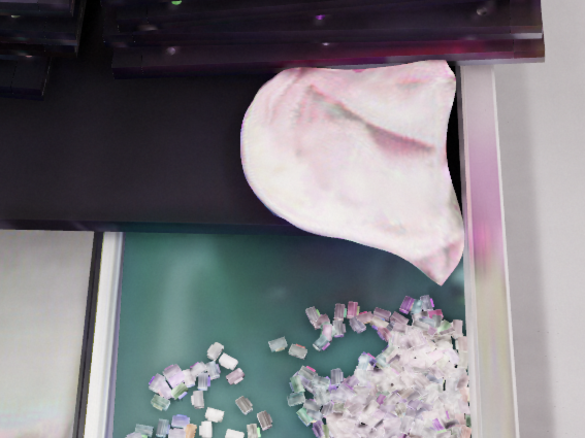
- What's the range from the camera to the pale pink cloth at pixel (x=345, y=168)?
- 827 mm
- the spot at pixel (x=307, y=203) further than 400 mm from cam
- yes
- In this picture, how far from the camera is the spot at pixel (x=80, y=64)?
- 915 mm
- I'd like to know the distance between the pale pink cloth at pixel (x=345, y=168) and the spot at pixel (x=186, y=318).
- 126 mm
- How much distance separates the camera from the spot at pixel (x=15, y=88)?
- 891 mm
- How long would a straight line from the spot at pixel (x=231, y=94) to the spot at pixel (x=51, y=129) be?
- 114 mm
